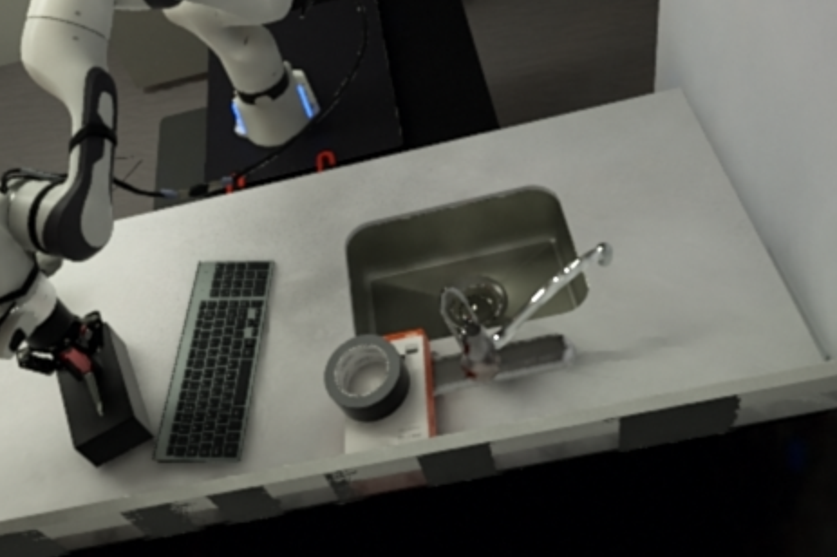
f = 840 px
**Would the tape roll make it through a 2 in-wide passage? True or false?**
false

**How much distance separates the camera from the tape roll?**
Approximately 45.4 in.

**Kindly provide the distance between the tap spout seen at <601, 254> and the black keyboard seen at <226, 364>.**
Just about 23.9 in.

